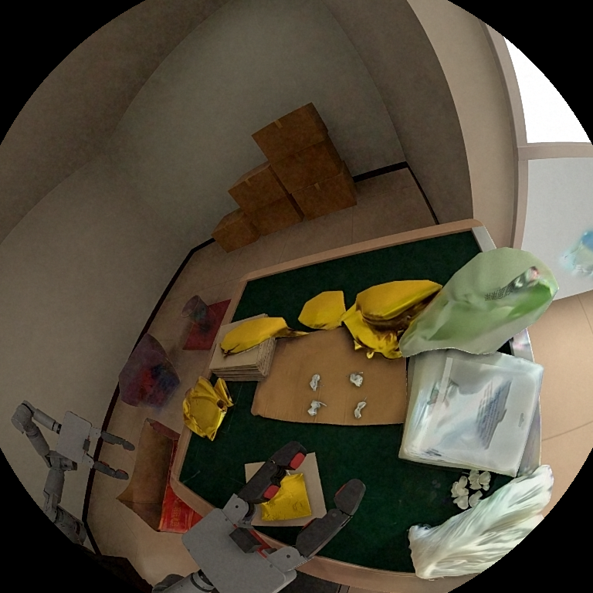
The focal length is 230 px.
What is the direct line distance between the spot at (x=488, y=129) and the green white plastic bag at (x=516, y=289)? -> It comes to 51.2 centimetres.
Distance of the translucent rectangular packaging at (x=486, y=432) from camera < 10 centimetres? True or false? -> false
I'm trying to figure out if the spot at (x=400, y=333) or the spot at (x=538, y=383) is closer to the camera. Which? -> The spot at (x=538, y=383) is closest.
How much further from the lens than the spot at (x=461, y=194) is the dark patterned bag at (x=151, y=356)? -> About 105.1 centimetres further away.
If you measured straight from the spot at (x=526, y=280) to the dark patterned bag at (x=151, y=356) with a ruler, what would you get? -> That's roughly 232.4 centimetres.
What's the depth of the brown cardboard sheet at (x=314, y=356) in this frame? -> Estimated at 56.4 centimetres.
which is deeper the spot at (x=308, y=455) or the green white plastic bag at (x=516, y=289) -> That would be the spot at (x=308, y=455).
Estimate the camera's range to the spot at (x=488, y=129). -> It's 36.8 centimetres away.
